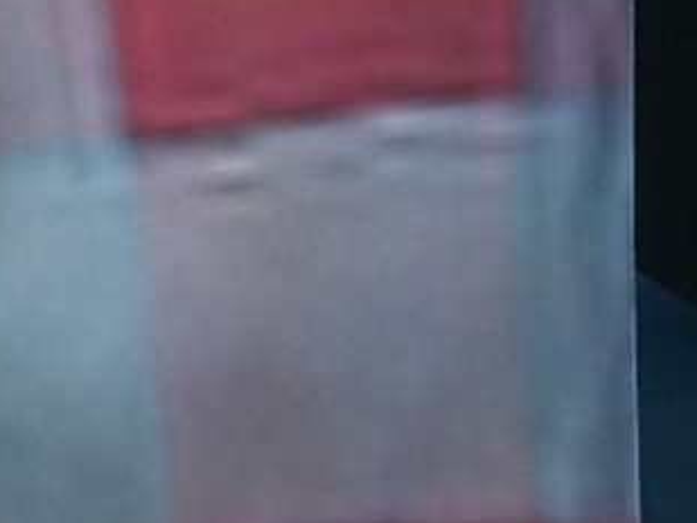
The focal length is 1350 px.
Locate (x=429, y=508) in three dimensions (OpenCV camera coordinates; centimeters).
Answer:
(0.8, 2.4, 13.3)

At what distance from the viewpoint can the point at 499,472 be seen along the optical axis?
5.24 inches

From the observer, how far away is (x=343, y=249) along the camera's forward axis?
0.417 feet

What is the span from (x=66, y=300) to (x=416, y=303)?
3.3 centimetres

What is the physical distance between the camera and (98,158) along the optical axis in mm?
123

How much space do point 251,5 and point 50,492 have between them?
0.050 meters

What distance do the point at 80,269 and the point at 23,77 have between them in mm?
18

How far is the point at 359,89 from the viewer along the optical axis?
0.408 ft

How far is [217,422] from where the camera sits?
5.07 inches

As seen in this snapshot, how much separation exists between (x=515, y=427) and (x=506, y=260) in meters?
0.016

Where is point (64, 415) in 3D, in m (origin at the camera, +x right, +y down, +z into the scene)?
(-0.027, 0.015, 0.127)

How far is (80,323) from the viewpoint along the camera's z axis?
0.125 metres

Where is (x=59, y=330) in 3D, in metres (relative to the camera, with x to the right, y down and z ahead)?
(-0.027, 0.006, 0.125)

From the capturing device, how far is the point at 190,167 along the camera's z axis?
12.4cm

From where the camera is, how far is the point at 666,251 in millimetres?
533

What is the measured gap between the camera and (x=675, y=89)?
0.506 metres
